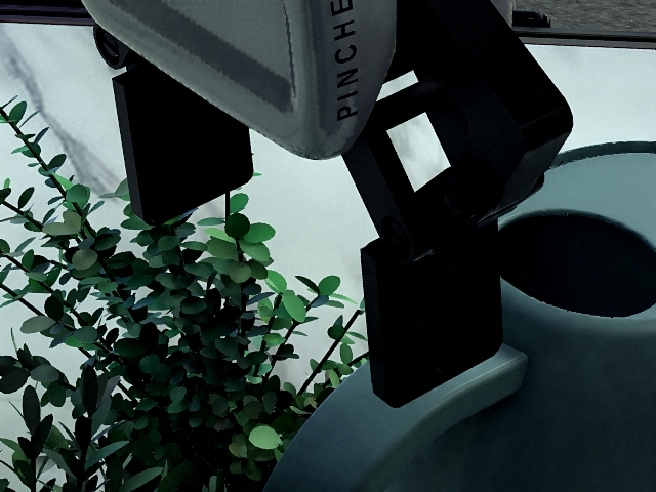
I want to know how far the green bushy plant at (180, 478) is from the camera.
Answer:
about 24.4 inches
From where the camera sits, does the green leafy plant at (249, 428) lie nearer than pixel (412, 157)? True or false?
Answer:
true
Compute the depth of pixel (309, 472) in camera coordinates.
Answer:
about 23.4 inches
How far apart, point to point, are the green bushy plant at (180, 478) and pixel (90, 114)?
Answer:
about 18.1 inches
